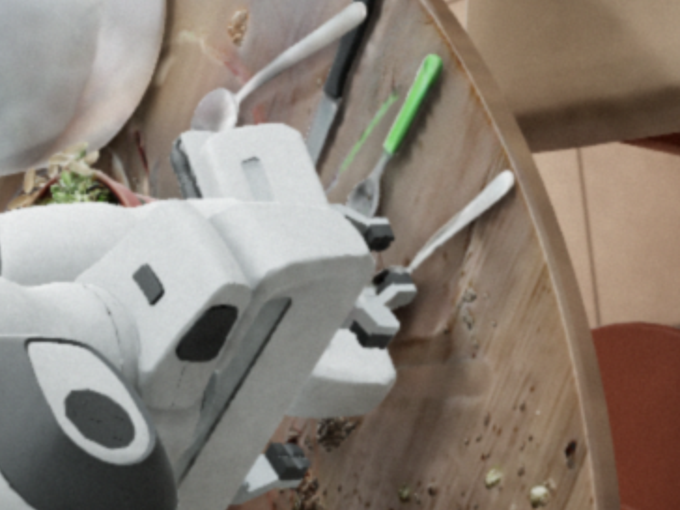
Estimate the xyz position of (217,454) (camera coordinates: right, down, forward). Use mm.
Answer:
(-58, 95, 1117)

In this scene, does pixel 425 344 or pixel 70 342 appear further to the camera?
pixel 425 344

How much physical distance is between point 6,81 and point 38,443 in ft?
2.43

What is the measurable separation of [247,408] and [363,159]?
50.3 cm

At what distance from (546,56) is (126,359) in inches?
35.52

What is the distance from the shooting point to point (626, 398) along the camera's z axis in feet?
7.71

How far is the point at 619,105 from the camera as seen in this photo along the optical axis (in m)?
1.82

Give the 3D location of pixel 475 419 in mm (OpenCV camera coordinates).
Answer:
(86, 105, 1491)

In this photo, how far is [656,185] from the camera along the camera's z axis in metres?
2.39

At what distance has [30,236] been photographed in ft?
4.38

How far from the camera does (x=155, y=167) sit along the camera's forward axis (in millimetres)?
1753

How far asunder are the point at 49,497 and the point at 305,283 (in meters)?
0.19

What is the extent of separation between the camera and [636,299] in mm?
2398

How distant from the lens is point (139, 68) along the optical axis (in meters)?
1.74

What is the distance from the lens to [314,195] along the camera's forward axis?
58.36 inches
